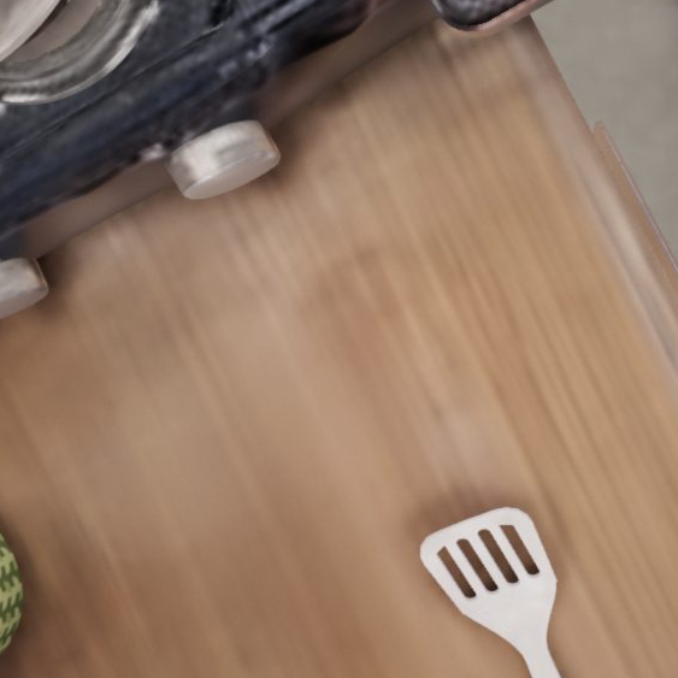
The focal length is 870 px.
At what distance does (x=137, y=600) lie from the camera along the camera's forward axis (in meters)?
0.299

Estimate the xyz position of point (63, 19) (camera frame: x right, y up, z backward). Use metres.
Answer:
(-0.073, 0.085, -0.231)

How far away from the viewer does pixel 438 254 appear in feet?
0.867

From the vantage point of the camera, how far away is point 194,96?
234mm

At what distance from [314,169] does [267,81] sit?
4.1 cm

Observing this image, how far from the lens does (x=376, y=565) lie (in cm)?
27.7

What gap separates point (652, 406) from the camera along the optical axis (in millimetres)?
252

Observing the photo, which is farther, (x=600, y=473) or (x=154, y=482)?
(x=154, y=482)

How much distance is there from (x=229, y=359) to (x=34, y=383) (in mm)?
73

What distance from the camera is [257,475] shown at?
0.285 m

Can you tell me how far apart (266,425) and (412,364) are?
0.052 m

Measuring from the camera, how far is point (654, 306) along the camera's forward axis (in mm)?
249

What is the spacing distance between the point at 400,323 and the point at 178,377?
77 mm

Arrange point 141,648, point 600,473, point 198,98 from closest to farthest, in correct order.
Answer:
point 198,98 < point 600,473 < point 141,648

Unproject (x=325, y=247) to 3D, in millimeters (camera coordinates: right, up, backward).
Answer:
(-4, 29, -273)

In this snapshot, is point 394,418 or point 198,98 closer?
point 198,98

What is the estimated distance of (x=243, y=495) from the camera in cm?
28.6

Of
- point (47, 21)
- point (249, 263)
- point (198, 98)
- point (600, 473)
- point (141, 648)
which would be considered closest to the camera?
point (47, 21)

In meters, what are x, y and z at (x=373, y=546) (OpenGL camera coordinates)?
(0.011, -0.066, -0.276)

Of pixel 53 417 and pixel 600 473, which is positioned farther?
pixel 53 417

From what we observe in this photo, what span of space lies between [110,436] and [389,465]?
0.318ft

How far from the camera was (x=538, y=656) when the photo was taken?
0.860 ft

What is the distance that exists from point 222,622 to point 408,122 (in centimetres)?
17.4
